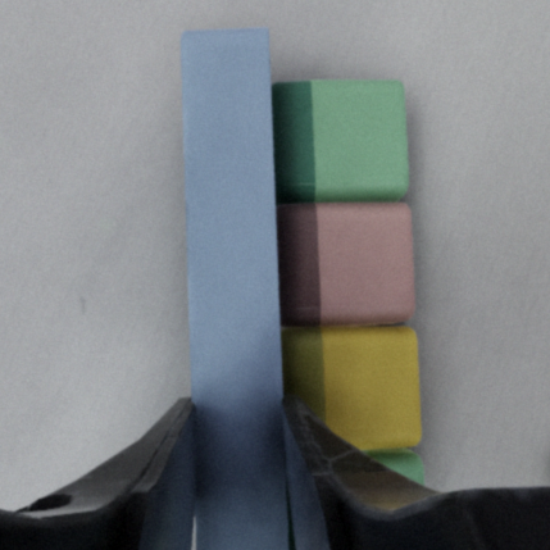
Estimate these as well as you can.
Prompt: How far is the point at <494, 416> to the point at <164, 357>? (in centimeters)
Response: roughly 12.9 centimeters

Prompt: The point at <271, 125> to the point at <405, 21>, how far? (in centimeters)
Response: roughly 9.6 centimeters

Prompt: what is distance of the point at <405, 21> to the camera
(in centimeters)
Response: roughly 20.8 centimeters

